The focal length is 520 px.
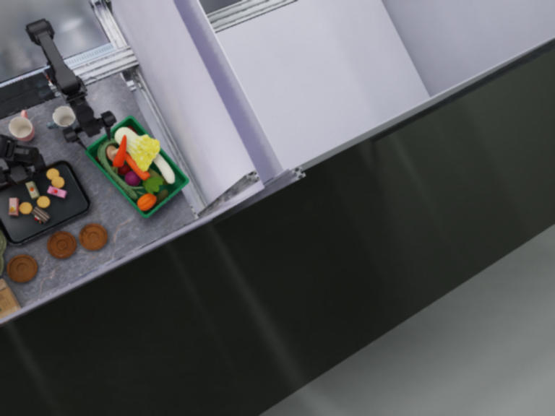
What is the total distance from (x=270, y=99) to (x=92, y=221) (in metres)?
0.947

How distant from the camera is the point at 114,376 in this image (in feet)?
9.215

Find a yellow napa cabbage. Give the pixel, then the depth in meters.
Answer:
(140, 154), 2.097 meters

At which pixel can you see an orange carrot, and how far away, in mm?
[154,181], 2112 mm

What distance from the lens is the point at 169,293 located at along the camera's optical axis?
9.610 ft

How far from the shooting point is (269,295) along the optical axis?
3077mm

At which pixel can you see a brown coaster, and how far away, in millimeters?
(66, 241), 2096 millimeters

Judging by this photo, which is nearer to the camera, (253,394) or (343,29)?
(343,29)

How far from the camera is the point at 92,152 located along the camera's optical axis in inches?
85.14

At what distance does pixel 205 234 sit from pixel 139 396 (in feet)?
3.112

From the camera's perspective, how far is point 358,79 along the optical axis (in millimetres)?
2523

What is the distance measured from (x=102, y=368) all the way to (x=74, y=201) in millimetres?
1118

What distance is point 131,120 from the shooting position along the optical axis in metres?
2.177

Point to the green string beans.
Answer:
(103, 159)

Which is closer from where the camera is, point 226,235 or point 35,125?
point 35,125

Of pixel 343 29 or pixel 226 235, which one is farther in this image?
pixel 226 235

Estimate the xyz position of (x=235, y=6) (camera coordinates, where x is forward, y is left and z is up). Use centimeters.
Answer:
(240.7, 19.5, 93.1)

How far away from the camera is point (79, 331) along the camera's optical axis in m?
2.788

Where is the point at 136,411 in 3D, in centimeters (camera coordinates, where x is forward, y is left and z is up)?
(281.8, 76.2, -109.8)

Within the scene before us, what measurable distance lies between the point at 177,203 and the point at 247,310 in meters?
1.038

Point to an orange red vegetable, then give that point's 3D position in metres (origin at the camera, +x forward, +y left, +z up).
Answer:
(120, 157), at (2.102, 0.633, 0.202)

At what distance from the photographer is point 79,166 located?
2148 millimetres
